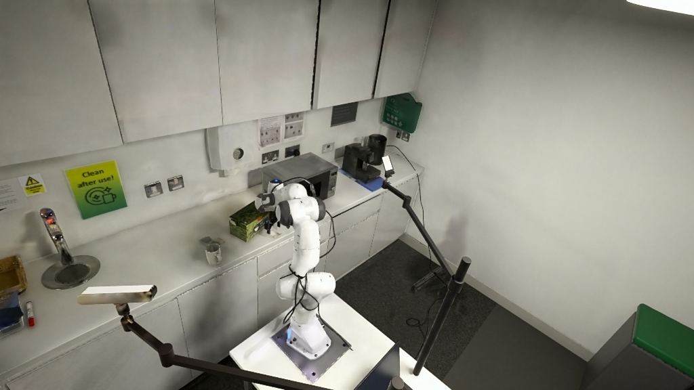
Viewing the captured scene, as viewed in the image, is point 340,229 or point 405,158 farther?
point 405,158

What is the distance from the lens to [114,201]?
1.720 meters

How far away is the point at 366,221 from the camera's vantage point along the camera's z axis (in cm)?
268.7

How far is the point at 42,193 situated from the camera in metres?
1.477

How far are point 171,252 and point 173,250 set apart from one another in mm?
17

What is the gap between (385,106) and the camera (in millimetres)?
3025

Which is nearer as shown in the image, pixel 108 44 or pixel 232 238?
pixel 108 44

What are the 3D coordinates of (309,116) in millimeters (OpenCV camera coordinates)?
(-286, -595, 2467)

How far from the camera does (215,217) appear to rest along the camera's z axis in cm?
203.6

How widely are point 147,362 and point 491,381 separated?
7.238 ft

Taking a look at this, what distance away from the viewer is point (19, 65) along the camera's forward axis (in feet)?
3.378

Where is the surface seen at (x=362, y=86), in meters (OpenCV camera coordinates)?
(0.108, -0.774, 2.308)

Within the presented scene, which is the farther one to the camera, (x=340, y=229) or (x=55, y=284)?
(x=340, y=229)

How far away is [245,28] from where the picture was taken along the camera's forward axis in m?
1.518

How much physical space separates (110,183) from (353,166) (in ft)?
5.357

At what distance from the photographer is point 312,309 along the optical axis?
1.430 meters

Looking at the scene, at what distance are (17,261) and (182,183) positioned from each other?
31.26 inches
